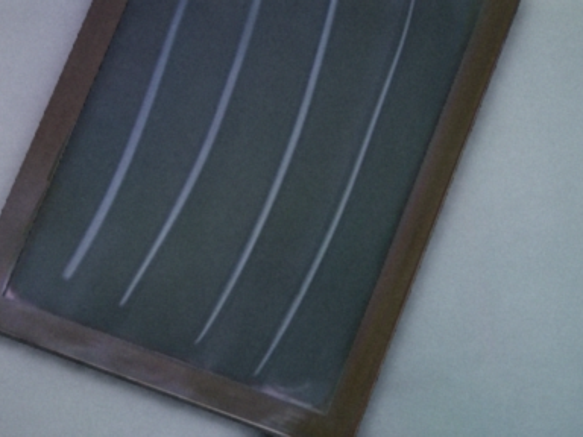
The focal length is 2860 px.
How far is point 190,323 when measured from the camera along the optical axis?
2.069 metres

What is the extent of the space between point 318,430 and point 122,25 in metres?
0.346

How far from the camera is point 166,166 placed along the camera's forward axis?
6.915ft

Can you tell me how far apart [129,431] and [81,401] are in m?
0.042

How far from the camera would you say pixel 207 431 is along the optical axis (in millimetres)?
2053

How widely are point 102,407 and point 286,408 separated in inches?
5.23

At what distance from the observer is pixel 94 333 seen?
2.061 meters

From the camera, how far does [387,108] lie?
2125 mm

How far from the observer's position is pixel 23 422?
6.735 feet

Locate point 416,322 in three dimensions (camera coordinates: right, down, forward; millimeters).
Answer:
(91, 76, 2082)

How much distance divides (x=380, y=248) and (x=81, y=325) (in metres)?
0.225

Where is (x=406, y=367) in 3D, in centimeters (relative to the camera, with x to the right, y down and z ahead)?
(8.3, 10.8, 207.1)

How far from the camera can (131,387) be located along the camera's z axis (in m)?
2.062

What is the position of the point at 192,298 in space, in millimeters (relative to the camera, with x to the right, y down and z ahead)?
(-72, 58, 2075)

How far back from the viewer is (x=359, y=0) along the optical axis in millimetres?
2153

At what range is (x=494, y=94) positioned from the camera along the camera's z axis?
7.021 ft

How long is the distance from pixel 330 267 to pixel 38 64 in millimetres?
271

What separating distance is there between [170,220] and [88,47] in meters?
0.149
